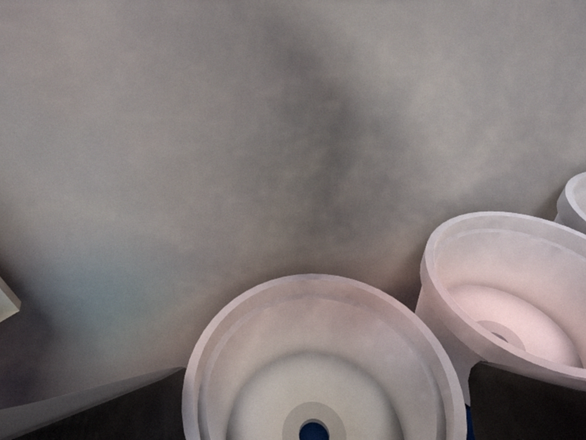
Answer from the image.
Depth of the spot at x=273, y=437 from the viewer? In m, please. 0.08 m or so.
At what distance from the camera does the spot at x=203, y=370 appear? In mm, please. About 71 mm.
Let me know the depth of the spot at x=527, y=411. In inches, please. I'd say 2 in.
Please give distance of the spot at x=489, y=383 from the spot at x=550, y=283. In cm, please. My estimate is 6 cm.
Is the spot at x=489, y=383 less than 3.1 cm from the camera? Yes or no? No.
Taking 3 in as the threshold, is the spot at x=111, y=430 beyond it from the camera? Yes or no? No.
